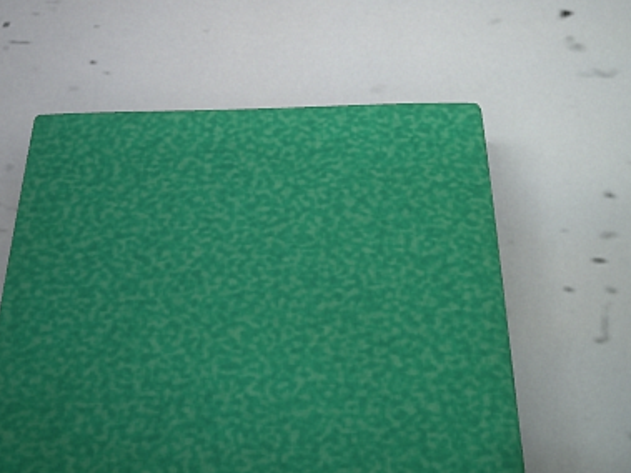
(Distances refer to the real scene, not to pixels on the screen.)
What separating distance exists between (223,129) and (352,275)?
0.03 meters

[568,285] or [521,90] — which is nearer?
[568,285]

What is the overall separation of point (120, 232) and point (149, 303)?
0.043 ft

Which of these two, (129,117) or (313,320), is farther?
(129,117)

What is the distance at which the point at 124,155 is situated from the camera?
0.19 m

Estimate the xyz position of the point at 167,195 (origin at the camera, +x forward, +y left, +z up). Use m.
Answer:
(0.182, 0.021, 0.006)

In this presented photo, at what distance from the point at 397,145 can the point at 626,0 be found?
73 mm

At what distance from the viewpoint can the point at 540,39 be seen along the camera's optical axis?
9.00 inches

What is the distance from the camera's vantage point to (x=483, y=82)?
223 mm

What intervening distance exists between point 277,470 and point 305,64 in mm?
94

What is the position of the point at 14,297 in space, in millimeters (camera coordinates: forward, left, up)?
(171, 40, -8)

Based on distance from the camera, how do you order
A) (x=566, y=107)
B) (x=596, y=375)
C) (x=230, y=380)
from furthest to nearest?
(x=566, y=107) → (x=596, y=375) → (x=230, y=380)

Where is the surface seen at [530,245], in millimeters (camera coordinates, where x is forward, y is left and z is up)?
(201, -34, -1)

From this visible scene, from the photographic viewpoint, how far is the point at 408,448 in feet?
0.51

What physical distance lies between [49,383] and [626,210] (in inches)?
3.76

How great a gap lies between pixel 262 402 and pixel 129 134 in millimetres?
50

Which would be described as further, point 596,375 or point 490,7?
point 490,7

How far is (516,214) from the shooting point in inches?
8.05

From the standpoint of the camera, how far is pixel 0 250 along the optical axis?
0.671 ft

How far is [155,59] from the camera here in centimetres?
23.0

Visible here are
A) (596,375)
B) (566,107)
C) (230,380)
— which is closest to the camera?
(230,380)

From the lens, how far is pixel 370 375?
0.16 m

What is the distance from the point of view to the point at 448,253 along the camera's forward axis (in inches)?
6.80
